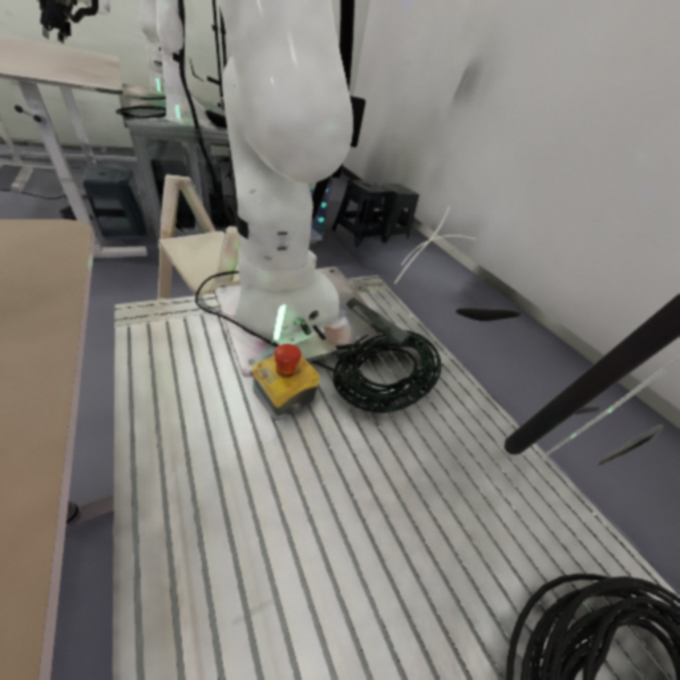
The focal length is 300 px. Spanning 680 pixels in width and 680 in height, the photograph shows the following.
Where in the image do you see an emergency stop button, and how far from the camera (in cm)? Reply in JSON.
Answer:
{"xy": [280, 385], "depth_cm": 42.3}

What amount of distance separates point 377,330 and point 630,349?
398 millimetres

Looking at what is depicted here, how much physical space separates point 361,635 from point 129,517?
0.279m

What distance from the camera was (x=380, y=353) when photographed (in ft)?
1.968

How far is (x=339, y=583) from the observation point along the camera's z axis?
0.325 m

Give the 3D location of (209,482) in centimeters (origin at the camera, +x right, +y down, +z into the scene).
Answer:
(-16.5, 18.0, 37.2)

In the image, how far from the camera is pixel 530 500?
437 mm

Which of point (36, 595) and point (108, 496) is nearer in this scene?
point (36, 595)

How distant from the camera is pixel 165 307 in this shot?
0.577 m

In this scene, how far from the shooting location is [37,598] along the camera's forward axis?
0.186 m

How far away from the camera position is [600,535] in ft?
1.374

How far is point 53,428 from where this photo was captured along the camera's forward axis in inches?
10.21

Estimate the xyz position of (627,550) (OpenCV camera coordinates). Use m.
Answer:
(0.402, 0.294, 0.413)

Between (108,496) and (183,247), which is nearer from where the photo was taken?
(183,247)

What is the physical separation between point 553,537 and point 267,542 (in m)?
0.383

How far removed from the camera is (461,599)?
33.5cm

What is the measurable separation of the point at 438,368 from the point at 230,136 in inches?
19.62

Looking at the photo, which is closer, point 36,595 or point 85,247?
point 36,595
